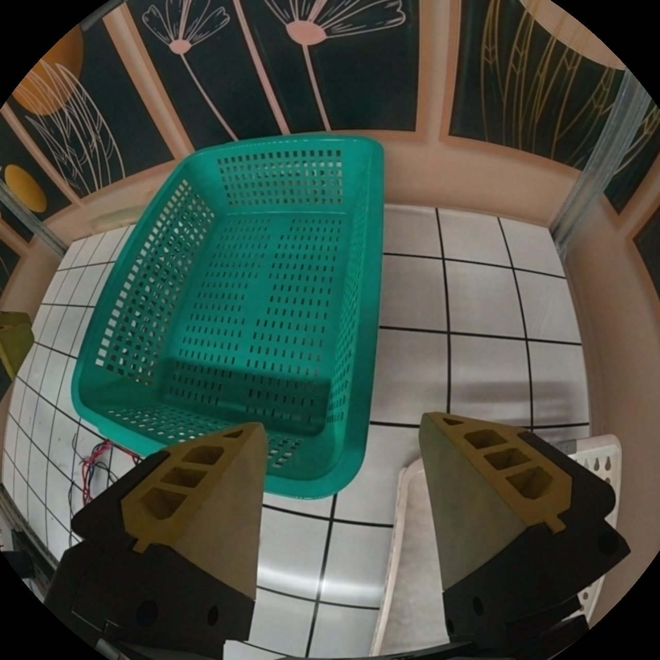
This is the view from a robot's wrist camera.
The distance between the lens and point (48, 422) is 28.7 cm.
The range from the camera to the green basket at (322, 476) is 13.9 cm.
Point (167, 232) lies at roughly 28.3 cm from the camera.
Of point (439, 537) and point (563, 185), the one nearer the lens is point (439, 537).
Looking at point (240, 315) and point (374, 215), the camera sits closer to point (374, 215).
